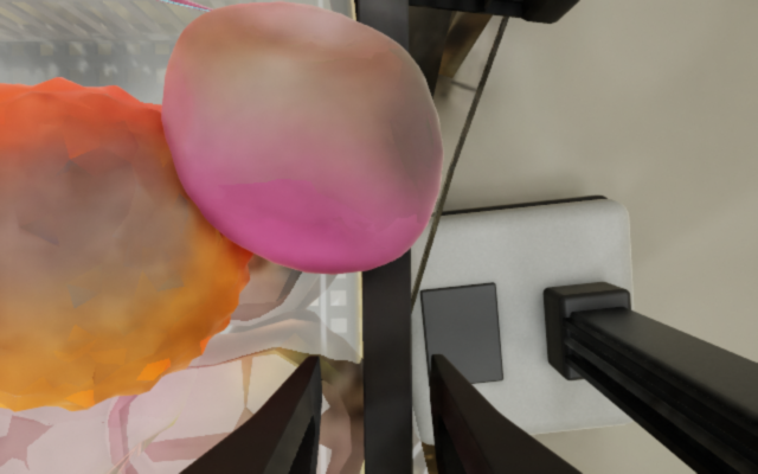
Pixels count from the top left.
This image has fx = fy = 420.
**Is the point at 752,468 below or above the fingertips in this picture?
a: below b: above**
a

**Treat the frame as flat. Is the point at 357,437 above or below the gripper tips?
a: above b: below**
b

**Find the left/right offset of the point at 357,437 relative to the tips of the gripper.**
Left by 6 mm.

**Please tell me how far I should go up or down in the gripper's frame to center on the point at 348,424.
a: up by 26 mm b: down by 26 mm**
b

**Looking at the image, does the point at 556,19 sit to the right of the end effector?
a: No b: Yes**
b

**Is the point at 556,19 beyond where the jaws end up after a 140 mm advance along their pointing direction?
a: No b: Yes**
b

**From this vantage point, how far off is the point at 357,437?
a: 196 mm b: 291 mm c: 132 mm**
c

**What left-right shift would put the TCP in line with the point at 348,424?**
Left by 8 mm.

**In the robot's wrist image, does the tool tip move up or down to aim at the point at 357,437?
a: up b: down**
b

